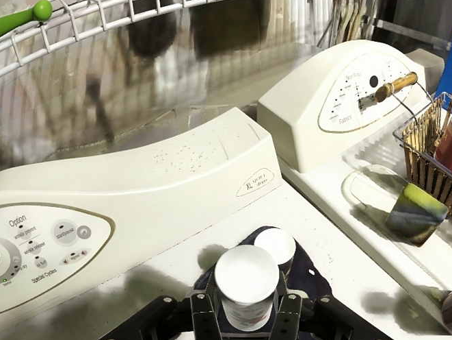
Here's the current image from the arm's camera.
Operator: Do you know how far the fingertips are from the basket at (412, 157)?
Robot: 32.0 cm.
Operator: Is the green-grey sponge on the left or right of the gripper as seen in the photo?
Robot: Right.
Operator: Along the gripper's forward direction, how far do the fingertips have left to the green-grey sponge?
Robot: 13.5 cm.
